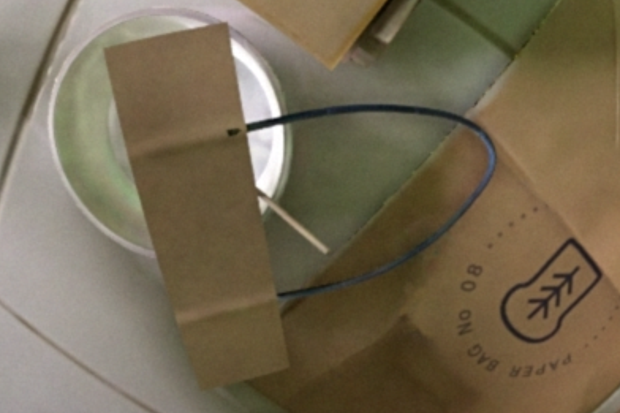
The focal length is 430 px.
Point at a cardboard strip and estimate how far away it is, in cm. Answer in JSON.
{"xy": [193, 233], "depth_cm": 16.5}
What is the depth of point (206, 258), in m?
0.17
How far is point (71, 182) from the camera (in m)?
0.18
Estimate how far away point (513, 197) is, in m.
0.19
